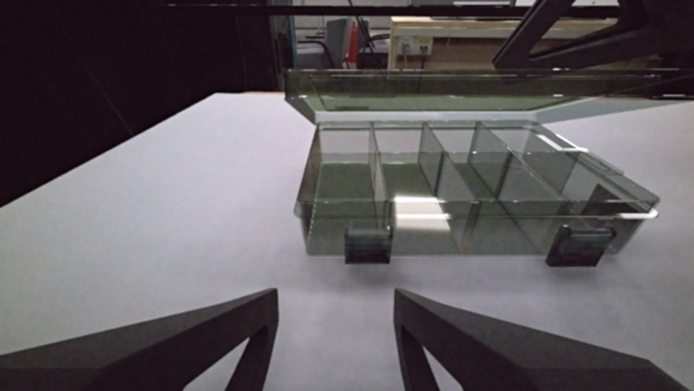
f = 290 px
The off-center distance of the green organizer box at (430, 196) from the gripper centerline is 69mm to the right.
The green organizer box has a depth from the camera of 224mm.
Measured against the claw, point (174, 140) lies left.
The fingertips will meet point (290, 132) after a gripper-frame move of 65mm to the left, 71mm up and 261mm forward.
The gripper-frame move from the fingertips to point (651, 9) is 136mm to the right, 117mm up and 39mm forward.
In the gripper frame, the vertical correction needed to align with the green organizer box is 18mm up.
